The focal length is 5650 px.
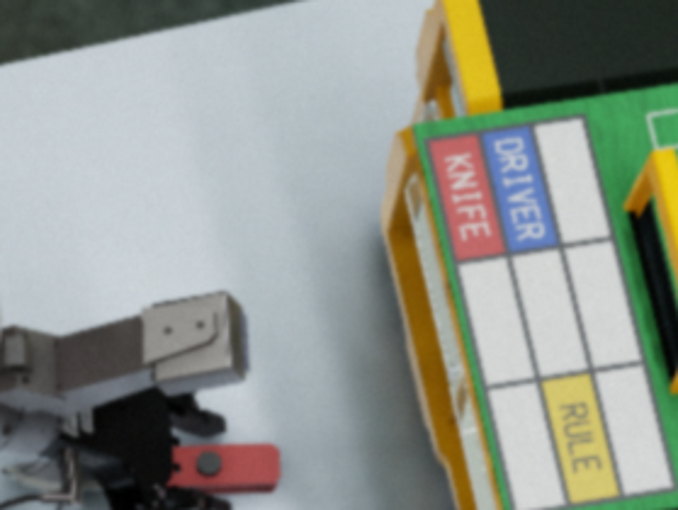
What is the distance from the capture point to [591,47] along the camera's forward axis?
9.672 ft

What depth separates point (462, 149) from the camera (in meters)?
2.91

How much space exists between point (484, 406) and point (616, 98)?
189mm

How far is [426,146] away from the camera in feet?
9.54

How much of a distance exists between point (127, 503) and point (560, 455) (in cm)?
34.1

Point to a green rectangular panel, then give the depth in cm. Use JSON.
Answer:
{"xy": [603, 382], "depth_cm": 286.6}

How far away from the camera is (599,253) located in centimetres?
289.4

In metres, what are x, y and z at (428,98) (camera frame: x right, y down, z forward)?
(0.049, -0.085, 3.049)

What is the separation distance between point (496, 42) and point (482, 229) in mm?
110

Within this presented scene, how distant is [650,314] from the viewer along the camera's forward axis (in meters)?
2.88

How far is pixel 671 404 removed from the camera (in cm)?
286.5

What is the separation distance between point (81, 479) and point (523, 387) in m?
0.38

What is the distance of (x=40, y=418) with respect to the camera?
3.02 meters

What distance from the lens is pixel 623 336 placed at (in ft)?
9.44

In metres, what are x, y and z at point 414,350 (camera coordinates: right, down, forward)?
(0.042, 0.054, 3.188)
